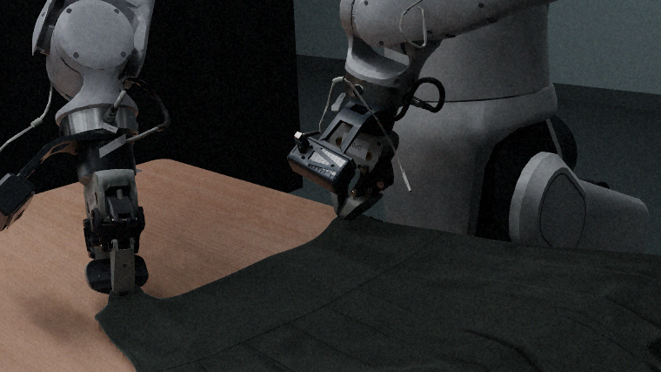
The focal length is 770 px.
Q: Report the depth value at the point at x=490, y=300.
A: 29.0 inches
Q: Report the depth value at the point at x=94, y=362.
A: 26.3 inches
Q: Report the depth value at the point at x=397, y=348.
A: 25.9 inches
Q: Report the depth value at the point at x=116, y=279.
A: 28.5 inches
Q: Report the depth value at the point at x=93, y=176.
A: 28.8 inches
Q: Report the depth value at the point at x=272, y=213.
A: 39.5 inches
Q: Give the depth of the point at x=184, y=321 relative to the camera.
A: 28.3 inches
